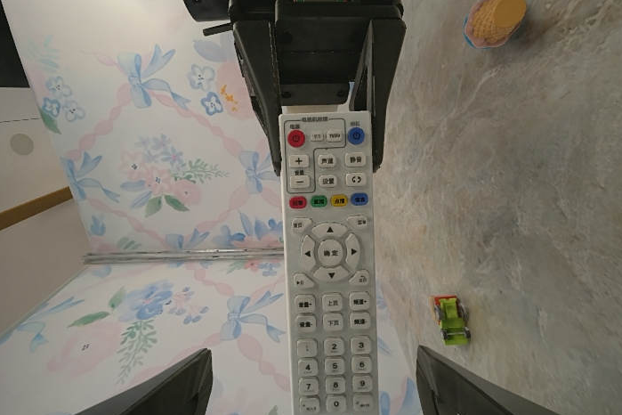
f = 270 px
Input: my fingertips and the white remote control at 343,385: how far apart in centimetres? No need to be exact. Number only.
Output: 5
Input: my fingertips and the spot at pixel 540,333: how far apart in centimetres? No need to be exact. Number only.
Output: 21
Input: my fingertips and the spot at pixel 306,321: how far apart in centimetres? No need to be exact. Number only.
Output: 4
Input: my fingertips and the spot at pixel 603,396: how far apart in centimetres? No need to be exact. Number only.
Output: 20
